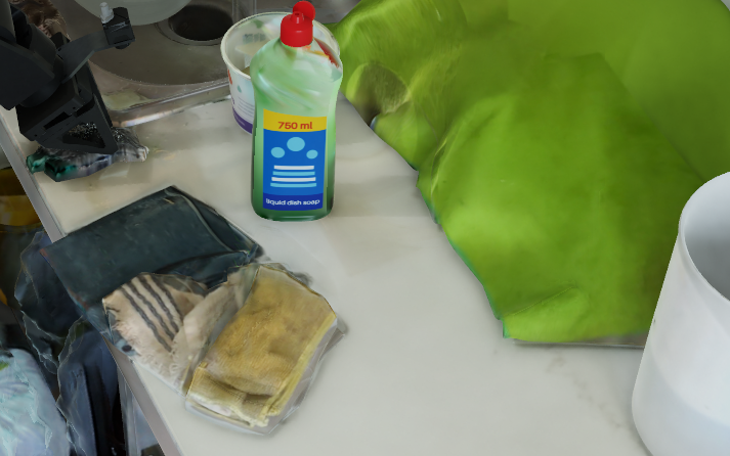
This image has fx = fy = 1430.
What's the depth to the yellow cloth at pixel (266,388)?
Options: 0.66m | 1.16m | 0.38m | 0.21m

1.16m

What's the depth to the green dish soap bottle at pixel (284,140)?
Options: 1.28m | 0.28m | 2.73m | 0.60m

1.28m

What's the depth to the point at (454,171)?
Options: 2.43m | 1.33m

1.33m

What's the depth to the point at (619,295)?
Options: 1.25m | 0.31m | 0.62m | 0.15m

1.25m

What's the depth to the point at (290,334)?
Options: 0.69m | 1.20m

1.20m

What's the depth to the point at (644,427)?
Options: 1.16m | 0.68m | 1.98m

1.16m

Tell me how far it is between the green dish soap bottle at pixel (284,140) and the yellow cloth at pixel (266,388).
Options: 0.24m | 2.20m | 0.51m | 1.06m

0.24m

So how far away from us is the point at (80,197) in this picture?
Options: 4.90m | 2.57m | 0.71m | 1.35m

1.35m

